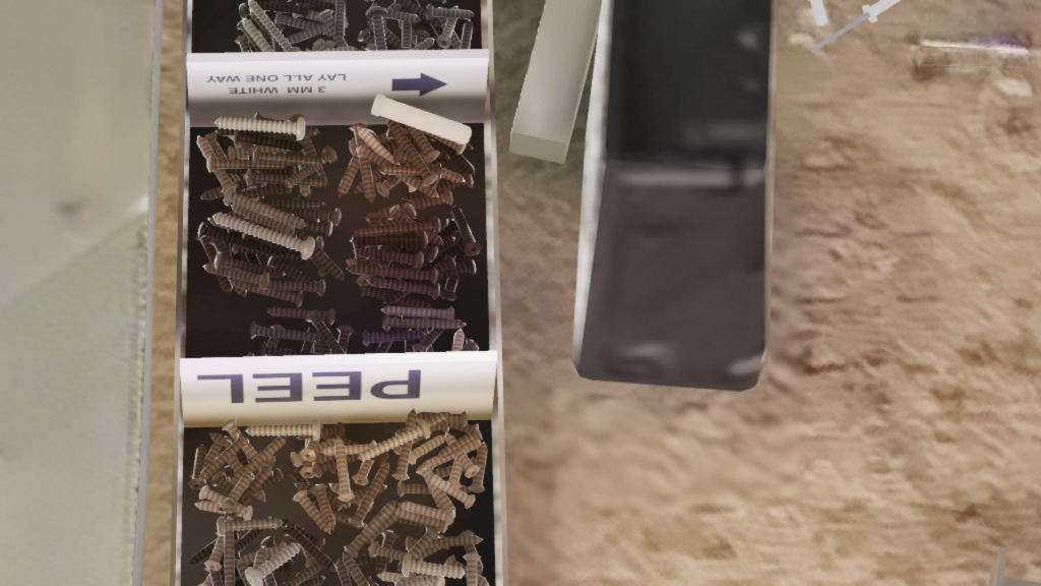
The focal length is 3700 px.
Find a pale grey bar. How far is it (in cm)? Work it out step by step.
Pixel: (568, 20)
Edges: (527, 69), (584, 83)
Apparent size = sqrt((584 - 527)**2 + (83 - 69)**2) = 59 px
True size ~ 1.9 cm
Distance from the camera = focal length * true size / apparent size = 3700 * 1.9 / 59 = 119.2 cm
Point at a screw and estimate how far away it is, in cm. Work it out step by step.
Pixel: (229, 526)
Edges: (216, 526), (278, 526)
Apparent size = 278 - 216 = 62 px
True size ~ 1.9 cm
Distance from the camera = focal length * true size / apparent size = 3700 * 1.9 / 62 = 113.4 cm
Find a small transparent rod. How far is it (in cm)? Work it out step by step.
Pixel: (997, 59)
Edges: (917, 55), (1027, 58)
Apparent size = sqrt((1027 - 917)**2 + (58 - 55)**2) = 110 px
True size ~ 3.7 cm
Distance from the camera = focal length * true size / apparent size = 3700 * 3.7 / 110 = 124.5 cm
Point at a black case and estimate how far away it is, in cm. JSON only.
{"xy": [669, 223], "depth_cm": 107.9}
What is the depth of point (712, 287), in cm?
110.9
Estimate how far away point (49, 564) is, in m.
1.082
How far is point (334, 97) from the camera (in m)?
1.194
